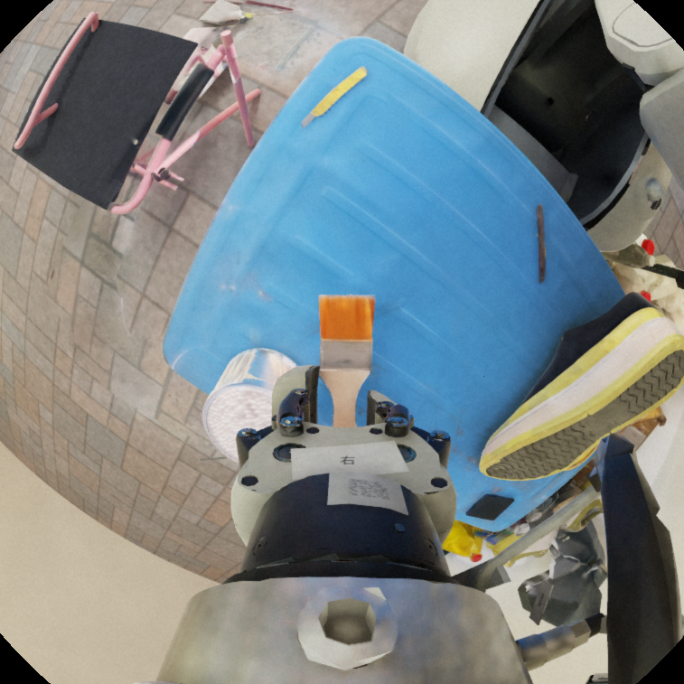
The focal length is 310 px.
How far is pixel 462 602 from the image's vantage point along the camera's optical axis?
3.5 cm

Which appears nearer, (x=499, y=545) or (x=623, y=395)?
(x=623, y=395)

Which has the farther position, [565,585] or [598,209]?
[565,585]

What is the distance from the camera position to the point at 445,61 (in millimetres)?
295

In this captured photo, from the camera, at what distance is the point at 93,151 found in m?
0.38

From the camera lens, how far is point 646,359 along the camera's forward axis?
0.519ft

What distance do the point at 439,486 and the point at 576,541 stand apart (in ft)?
3.29

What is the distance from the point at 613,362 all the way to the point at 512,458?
0.465 ft

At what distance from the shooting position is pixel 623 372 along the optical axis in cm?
17.7

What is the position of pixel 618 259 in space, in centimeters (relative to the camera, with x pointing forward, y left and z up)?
(58.3, -75.1, 22.5)

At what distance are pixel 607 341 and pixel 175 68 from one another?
2.399ft

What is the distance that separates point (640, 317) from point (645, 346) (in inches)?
1.38

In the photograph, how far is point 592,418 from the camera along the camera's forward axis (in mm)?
205

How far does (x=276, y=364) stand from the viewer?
0.27m

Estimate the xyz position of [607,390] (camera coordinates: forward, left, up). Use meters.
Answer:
(0.187, -0.219, -0.040)

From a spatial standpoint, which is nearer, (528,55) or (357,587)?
(357,587)

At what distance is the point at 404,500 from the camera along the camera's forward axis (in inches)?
2.86
